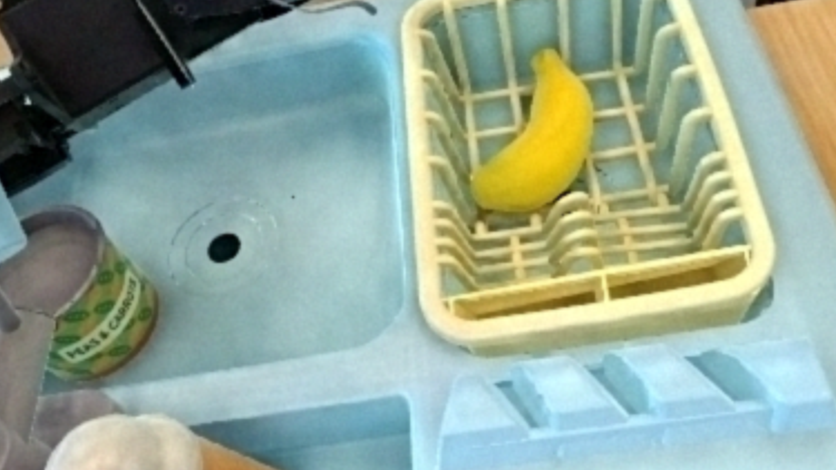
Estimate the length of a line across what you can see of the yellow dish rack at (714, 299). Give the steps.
Actual span ≈ 13.0 cm
Edges: (410, 176), (737, 132)
Apparent span = sqrt((737 - 410)^2 + (176 - 132)^2) = 330 px
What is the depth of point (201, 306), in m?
0.383
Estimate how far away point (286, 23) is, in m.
0.405
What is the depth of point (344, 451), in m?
0.310
